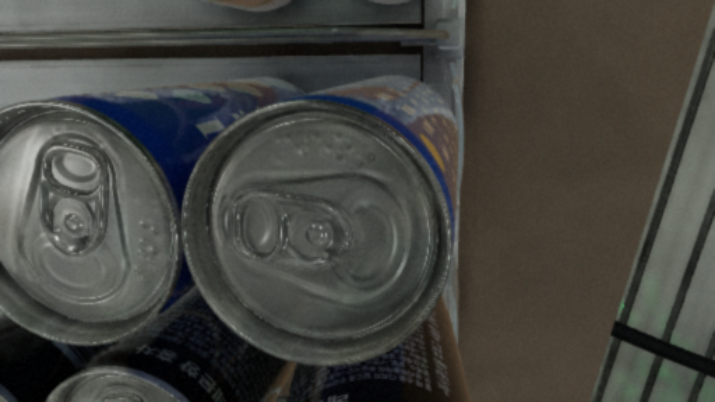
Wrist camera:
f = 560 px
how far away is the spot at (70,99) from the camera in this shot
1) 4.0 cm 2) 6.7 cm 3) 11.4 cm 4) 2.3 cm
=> 3) 11.4 cm
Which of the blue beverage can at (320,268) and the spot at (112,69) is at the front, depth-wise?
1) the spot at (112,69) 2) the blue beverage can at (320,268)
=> 2) the blue beverage can at (320,268)
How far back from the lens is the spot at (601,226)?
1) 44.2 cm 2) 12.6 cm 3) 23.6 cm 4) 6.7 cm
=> 3) 23.6 cm
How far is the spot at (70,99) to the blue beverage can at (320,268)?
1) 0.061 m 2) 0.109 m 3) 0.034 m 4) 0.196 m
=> 1) 0.061 m
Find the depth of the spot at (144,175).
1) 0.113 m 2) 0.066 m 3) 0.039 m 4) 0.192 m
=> 1) 0.113 m
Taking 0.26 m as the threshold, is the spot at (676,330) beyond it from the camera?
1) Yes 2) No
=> 1) Yes
